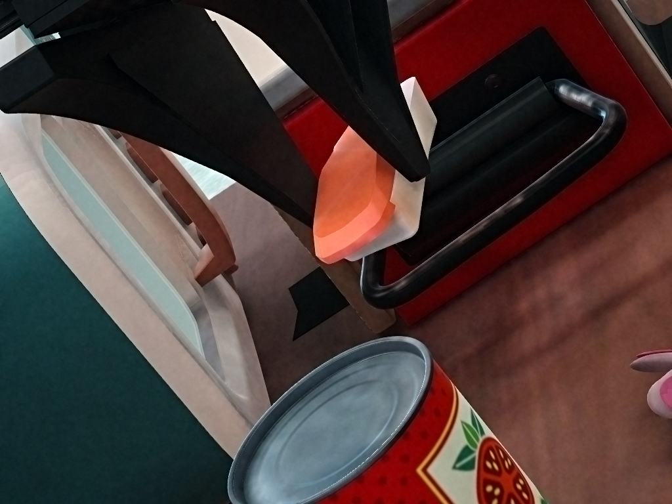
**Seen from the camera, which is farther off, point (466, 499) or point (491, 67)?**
point (491, 67)

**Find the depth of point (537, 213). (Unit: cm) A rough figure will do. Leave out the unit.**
78

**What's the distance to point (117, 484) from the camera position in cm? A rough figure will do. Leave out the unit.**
73

